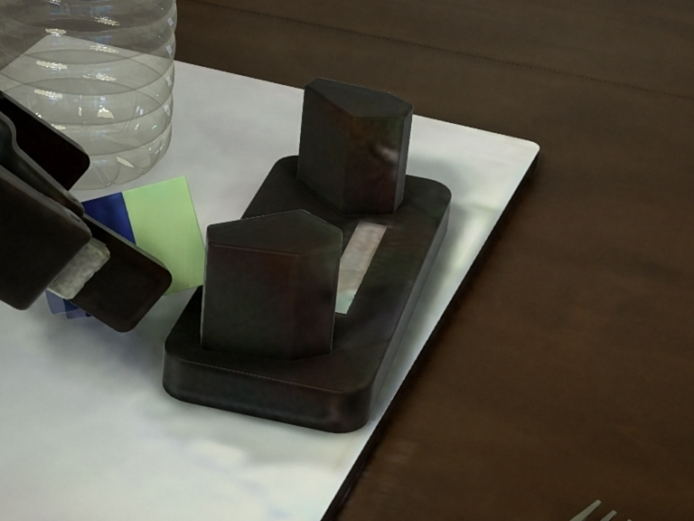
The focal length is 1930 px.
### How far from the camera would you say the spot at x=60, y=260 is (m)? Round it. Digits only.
0.48

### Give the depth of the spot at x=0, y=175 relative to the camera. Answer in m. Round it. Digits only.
0.47

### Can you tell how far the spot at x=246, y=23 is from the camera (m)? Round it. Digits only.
0.80

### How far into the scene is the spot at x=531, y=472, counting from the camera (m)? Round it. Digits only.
0.54

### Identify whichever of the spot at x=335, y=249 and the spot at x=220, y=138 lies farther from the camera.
spot at x=220, y=138

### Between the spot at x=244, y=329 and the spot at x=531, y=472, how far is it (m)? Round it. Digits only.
0.09

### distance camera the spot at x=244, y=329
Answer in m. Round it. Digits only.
0.54

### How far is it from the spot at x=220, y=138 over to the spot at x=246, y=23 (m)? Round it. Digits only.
0.12

